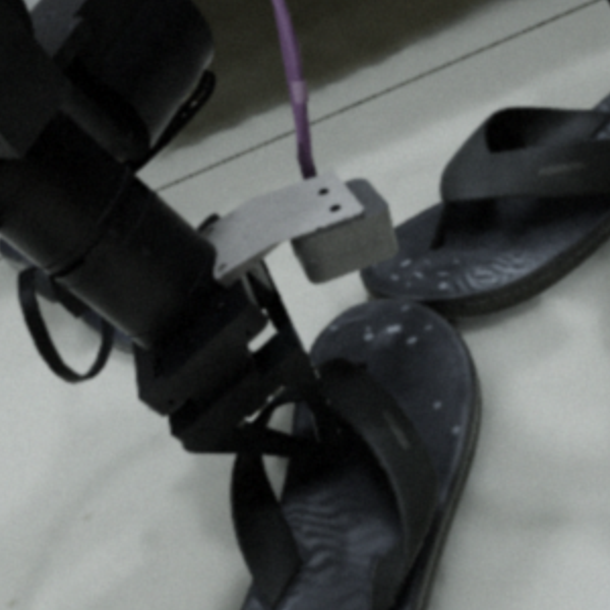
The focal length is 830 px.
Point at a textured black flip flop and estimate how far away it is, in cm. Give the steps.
Location: (352, 578)
Endpoints: (233, 526), (435, 584)
Span in the image = √((435 - 233)² + (584 - 526)²) = 210 px
True span ≈ 9.3 cm
Distance = focal length · true span / span in the image = 830 · 9.3 / 210 = 36.8 cm
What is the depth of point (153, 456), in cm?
49.5
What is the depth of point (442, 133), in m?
0.607
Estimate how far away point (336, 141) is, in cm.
66.0
